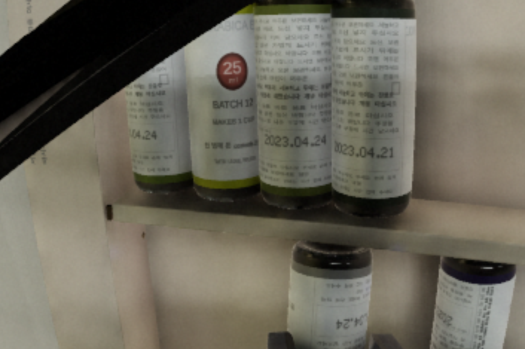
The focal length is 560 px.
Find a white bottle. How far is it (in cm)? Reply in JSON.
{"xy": [284, 31], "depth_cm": 14.6}
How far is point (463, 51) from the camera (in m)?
0.15
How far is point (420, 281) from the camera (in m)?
0.18
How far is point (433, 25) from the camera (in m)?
0.15
